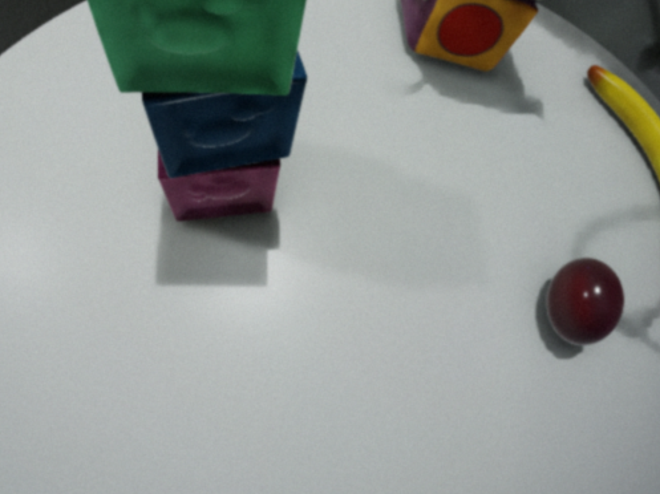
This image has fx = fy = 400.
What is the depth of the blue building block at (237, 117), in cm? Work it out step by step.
Physical size ≈ 5.3 cm
Edges: (155, 140), (301, 101)
Apparent size = √((301 − 155)² + (140 − 101)²) = 151 px
Distance = focal length × physical size / apparent size = 400 × 5.3 / 151 = 14.0 cm
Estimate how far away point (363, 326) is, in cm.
20.5
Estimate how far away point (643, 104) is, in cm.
27.4
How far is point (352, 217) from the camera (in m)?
0.226
